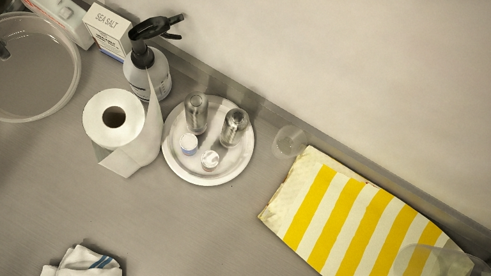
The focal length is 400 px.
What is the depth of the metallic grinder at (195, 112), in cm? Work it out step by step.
Real size ≈ 4.6 cm
Endpoints: (185, 112), (207, 112)
Size in pixels = 207 − 185 = 22 px
Depth = focal length × real size ÷ size in pixels = 400 × 4.6 ÷ 22 = 83.6 cm
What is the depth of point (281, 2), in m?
0.57
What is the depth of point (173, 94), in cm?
102.1
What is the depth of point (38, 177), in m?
0.94
